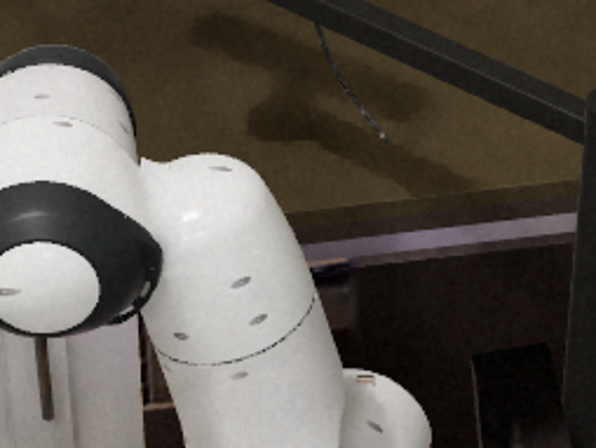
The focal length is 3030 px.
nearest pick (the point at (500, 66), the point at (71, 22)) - the point at (500, 66)
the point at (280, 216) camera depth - 1.89 metres
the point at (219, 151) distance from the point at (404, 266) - 0.20 metres
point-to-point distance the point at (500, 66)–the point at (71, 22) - 0.67 metres
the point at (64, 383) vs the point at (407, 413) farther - the point at (64, 383)
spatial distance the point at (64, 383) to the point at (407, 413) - 0.73 metres
